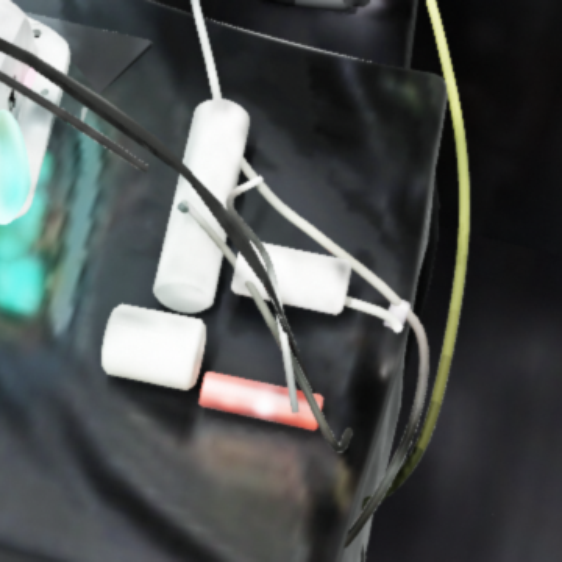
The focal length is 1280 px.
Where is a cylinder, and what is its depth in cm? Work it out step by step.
Location: (144, 348)
Edge pixels: (104, 337), (202, 356)
Size in pixels = sqrt((202 - 104)^2 + (356 - 337)^2) = 100 px
Physical size ≈ 6.1 cm
Depth = focal length * physical size / size in pixels = 1280 * 6.1 / 100 = 78.1 cm
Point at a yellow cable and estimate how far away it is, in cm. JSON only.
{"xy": [434, 406], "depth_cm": 81.7}
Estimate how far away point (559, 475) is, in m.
1.574
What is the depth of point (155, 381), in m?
0.761
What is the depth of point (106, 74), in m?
0.917
